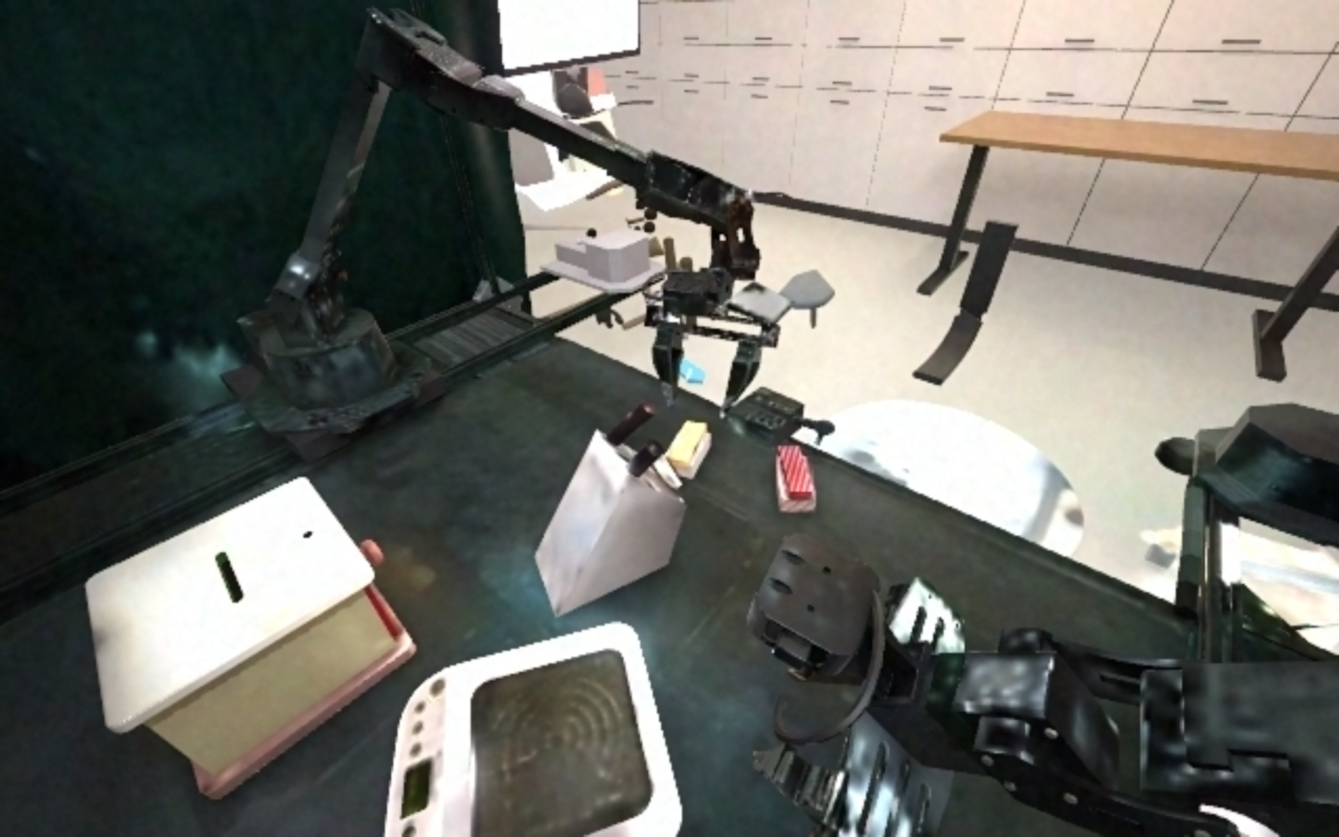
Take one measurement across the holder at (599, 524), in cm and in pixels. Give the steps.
Physical size ~ 11.7 cm
Edges: (556, 509), (667, 564)
Apparent size = sqrt((667 - 556)**2 + (564 - 509)**2) = 124 px
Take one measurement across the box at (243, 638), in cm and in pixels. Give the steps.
Physical size ~ 18.3 cm
Edges: (189, 529), (295, 742)
Apparent size = sqrt((295 - 189)**2 + (742 - 529)**2) = 238 px
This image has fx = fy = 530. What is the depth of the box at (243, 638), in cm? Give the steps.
Depth = focal length * physical size / apparent size = 530 * 18.3 / 238 = 40.8 cm
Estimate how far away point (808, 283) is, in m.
1.44
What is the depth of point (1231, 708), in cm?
16.7
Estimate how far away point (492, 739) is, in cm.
36.7
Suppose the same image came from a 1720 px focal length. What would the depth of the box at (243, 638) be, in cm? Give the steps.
Depth = focal length * physical size / apparent size = 1720 * 18.3 / 238 = 132.3 cm
